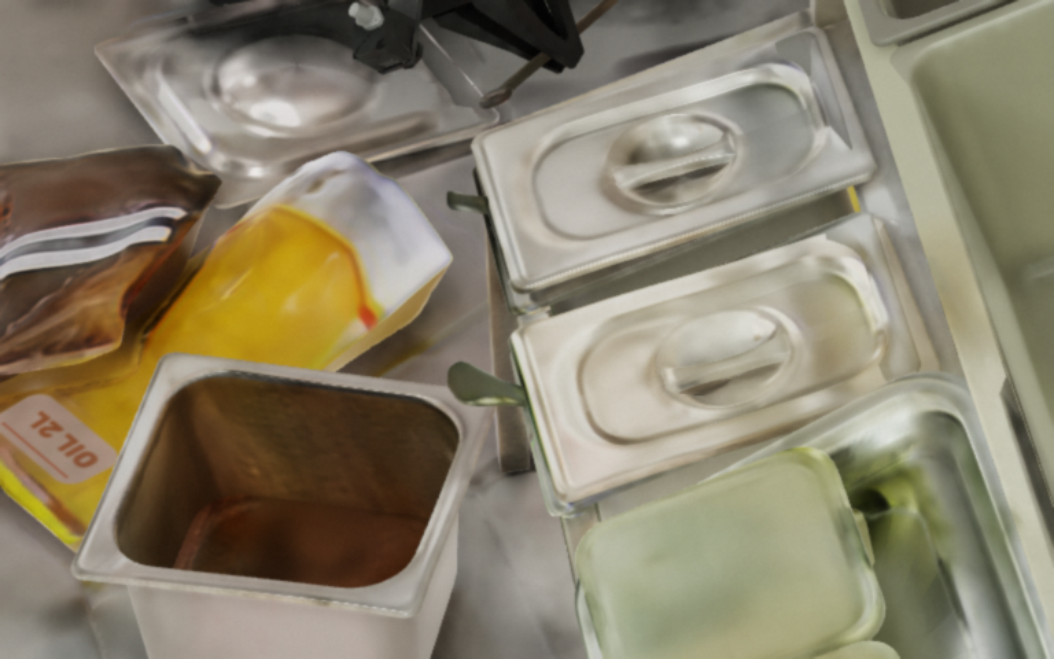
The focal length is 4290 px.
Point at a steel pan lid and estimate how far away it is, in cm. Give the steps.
Position in the image: (743, 360)
Endpoints: (531, 419), (878, 309)
Size in the image = √((878 − 531)² + (419 − 309)²) = 364 px
True size ≈ 16.1 cm
Depth = focal length × true size / size in the image = 4290 × 16.1 / 364 = 189.8 cm
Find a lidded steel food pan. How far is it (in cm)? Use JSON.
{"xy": [899, 360], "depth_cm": 186.5}
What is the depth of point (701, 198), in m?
1.973
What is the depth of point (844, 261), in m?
1.916
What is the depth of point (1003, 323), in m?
1.843
